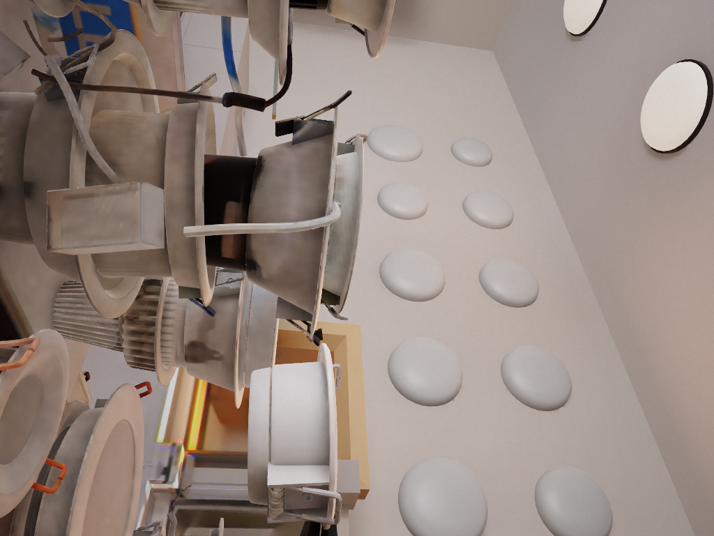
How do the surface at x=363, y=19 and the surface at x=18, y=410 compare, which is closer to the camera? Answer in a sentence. The nearer one is the surface at x=18, y=410.
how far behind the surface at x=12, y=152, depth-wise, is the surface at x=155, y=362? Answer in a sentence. The surface at x=155, y=362 is 6.3 inches farther back.
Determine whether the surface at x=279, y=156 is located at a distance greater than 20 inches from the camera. no
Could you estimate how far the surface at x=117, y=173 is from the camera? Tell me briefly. Depth: 13.8 inches.
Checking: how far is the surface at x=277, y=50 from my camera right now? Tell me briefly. Looks like 12.9 inches.
